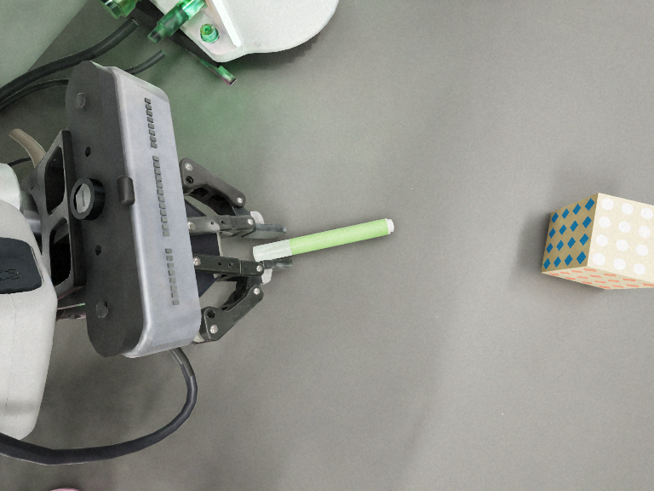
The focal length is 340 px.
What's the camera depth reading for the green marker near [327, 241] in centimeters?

Looks like 31.0 cm.

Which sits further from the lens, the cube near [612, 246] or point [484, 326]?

Point [484, 326], it's more distant.

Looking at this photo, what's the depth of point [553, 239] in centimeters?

Estimated at 30.6 cm.

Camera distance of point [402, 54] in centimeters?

35.3 cm, roughly.

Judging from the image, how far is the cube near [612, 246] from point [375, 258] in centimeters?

It comes to 18.3 cm.

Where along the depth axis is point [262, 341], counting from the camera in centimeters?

The camera is 31.1 cm from point [262, 341].

